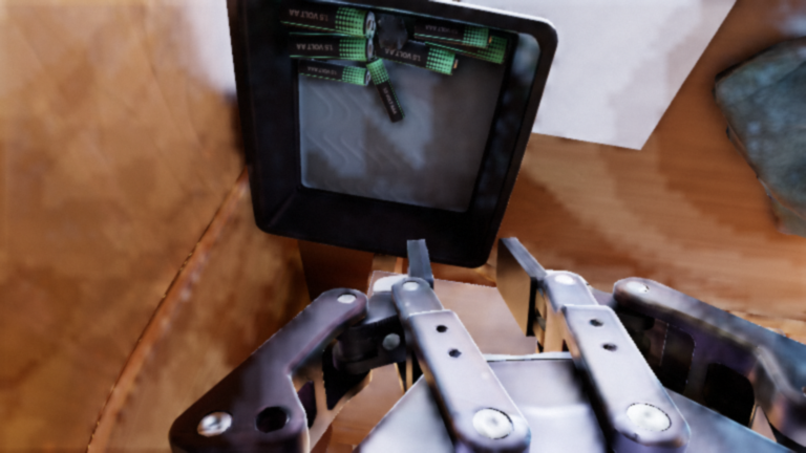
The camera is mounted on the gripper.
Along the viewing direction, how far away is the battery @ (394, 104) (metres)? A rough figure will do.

~0.28 metres

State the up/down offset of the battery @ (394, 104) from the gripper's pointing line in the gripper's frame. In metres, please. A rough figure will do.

up: 0.05 metres

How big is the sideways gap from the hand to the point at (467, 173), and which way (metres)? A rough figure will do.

right: 0.03 metres

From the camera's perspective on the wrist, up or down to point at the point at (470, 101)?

up

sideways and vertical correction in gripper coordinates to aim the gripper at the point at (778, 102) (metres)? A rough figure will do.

right: 0.19 metres / up: 0.06 metres

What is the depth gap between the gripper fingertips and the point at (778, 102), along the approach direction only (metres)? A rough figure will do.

~0.08 metres

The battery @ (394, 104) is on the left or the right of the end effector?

left

